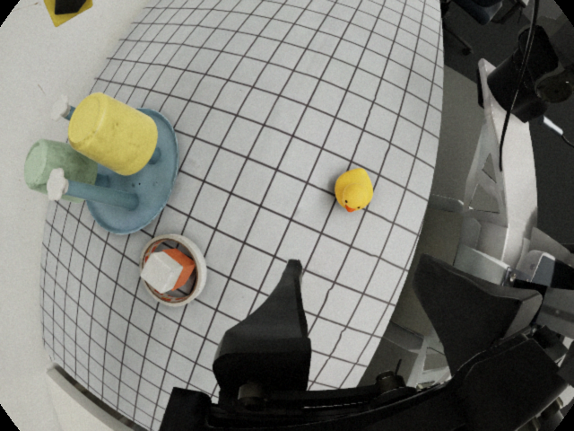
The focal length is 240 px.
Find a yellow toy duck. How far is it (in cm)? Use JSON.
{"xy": [354, 185], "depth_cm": 23.6}
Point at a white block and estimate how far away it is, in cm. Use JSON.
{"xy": [157, 272], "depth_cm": 21.3}
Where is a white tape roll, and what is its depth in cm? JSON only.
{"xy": [171, 301], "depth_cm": 25.5}
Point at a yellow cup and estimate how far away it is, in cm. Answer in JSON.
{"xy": [92, 126], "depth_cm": 14.3}
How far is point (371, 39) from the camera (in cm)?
28.3
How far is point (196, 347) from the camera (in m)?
0.268
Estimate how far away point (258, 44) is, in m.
0.285
